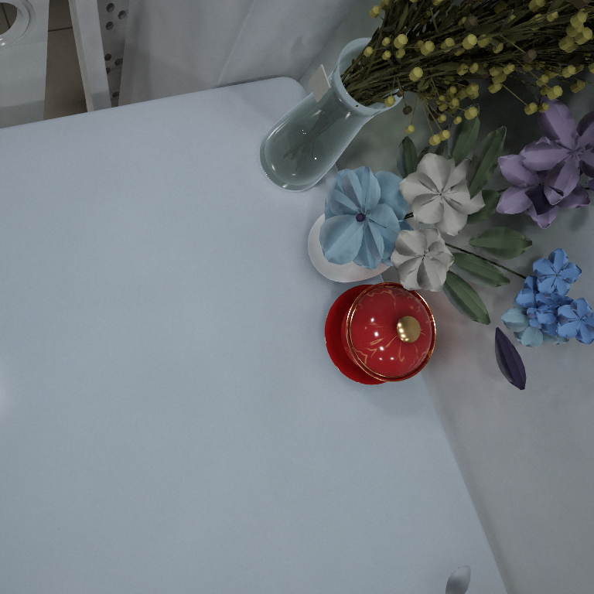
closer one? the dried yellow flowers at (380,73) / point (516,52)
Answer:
Point (516,52).
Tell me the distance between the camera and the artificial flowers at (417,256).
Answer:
50.8 cm.
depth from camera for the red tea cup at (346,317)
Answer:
68.6 cm.
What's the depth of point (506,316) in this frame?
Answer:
51.6 cm.
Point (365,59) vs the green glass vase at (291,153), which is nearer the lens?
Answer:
Point (365,59).
